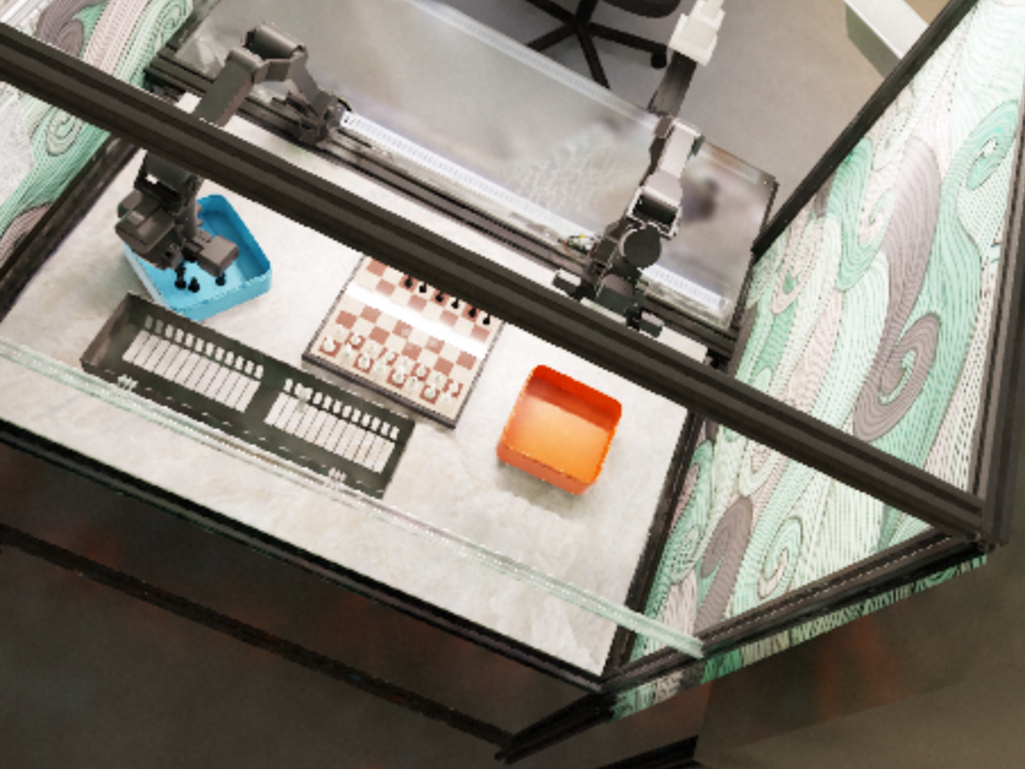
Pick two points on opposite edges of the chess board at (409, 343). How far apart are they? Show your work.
True size ~ 28.7 cm
Endpoints: (331, 306), (480, 377)
Size in the image = sqrt((480 - 331)**2 + (377 - 306)**2) = 165 px
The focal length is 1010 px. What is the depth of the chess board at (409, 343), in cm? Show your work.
Depth = focal length * true size / size in the image = 1010 * 28.7 / 165 = 175.7 cm
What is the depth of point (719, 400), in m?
0.81
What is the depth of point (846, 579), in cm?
106.0
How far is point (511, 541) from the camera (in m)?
1.72
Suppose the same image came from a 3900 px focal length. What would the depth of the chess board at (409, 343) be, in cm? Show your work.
Depth = focal length * true size / size in the image = 3900 * 28.7 / 165 = 678.4 cm
